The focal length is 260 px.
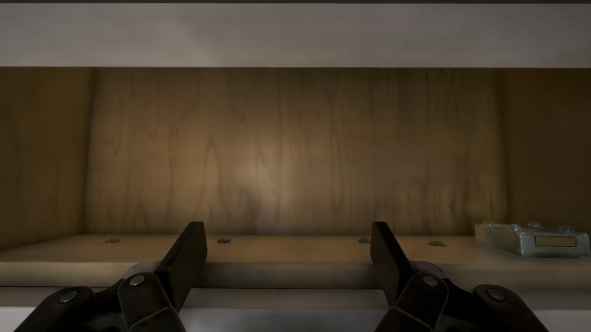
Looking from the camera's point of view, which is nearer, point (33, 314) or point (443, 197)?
point (33, 314)

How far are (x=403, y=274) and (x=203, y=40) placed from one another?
4.30 inches

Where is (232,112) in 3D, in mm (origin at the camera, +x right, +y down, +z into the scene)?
(-54, -46, 227)

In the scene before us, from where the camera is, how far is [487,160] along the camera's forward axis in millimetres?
220

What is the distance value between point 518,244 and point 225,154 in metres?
0.21

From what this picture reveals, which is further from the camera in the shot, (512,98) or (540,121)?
(512,98)

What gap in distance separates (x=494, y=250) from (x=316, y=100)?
16.7 centimetres

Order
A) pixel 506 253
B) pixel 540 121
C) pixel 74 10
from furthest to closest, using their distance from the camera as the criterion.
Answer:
pixel 540 121, pixel 506 253, pixel 74 10

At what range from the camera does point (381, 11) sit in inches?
2.86

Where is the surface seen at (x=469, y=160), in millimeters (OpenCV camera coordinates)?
(147, -5, 221)

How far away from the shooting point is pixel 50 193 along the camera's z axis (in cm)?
19.1

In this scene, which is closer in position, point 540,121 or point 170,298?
point 170,298

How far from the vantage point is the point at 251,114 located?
227mm

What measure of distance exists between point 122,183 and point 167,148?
0.154 ft

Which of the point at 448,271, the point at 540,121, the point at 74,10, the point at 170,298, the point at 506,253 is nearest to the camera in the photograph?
the point at 74,10

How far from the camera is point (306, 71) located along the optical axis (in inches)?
9.04

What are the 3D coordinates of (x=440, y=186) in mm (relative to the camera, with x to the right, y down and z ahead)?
(121, 18, 219)

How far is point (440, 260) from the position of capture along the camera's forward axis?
140 mm

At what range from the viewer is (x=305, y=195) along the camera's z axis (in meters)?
0.22

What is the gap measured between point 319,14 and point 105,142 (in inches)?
9.03

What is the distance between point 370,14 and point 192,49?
6.1 centimetres

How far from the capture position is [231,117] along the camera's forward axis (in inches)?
8.92

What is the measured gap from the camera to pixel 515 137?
0.686ft
